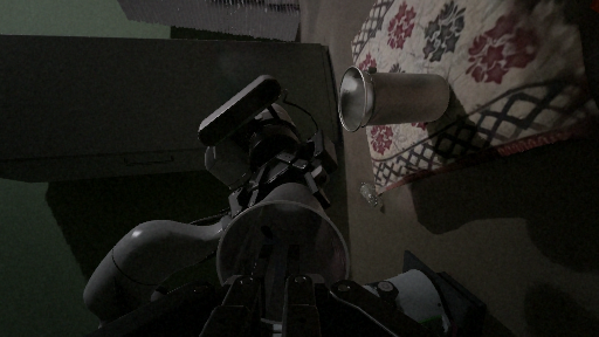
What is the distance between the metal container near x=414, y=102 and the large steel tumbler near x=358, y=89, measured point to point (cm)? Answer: roughly 11.3 centimetres
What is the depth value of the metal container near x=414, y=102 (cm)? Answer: roughly 45.7 centimetres
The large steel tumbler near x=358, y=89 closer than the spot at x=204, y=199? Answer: yes
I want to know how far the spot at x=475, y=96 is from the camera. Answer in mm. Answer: roughly 426 millimetres
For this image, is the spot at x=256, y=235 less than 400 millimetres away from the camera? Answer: yes
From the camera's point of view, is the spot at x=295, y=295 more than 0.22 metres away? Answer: no
